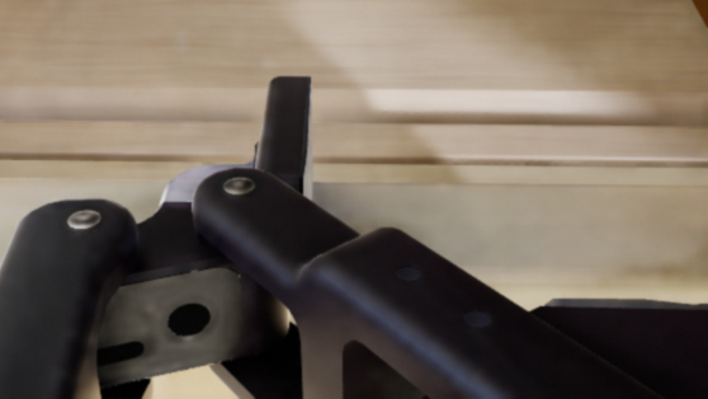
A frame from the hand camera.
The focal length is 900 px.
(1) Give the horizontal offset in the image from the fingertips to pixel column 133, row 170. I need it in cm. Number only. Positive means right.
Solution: -12.1
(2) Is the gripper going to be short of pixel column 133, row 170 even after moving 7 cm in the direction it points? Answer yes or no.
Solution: Yes
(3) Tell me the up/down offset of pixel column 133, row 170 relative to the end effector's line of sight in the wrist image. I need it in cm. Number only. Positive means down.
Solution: +10.5
